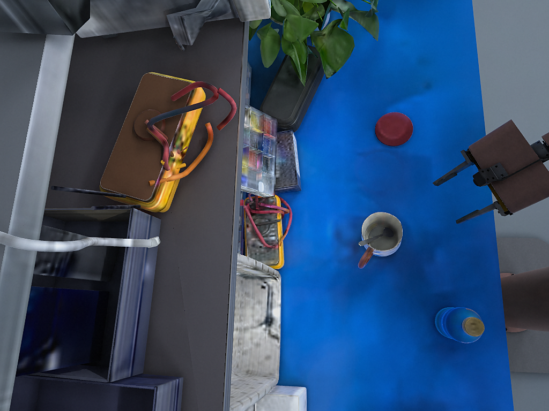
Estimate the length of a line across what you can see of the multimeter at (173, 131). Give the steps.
Real size ≈ 16.8 cm
Edge pixels: (142, 209), (194, 81)
Apparent size = √((194 - 142)² + (209 - 81)²) = 138 px
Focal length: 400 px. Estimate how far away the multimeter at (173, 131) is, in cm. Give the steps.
Distance = focal length · real size / apparent size = 400 · 16.8 / 138 = 48.7 cm
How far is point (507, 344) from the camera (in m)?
1.447
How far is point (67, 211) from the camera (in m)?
0.500
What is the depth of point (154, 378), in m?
0.466
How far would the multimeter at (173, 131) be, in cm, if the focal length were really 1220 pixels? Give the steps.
Distance = focal length · real size / apparent size = 1220 · 16.8 / 138 = 148.5 cm
